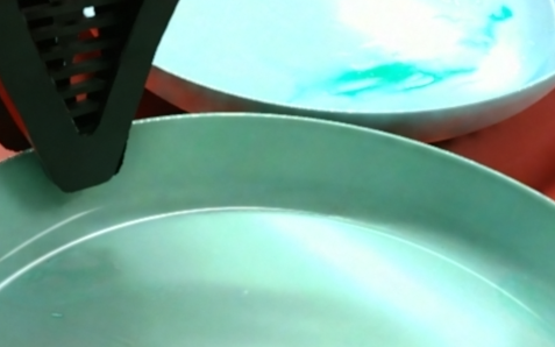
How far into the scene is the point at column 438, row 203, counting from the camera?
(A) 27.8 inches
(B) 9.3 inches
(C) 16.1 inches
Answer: B
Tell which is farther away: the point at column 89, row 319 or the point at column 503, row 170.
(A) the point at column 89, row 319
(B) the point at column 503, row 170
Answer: B
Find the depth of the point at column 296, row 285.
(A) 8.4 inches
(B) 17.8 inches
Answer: A
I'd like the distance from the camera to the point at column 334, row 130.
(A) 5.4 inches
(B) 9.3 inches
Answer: B
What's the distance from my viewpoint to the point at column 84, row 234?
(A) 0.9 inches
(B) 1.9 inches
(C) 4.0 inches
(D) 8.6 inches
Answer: D
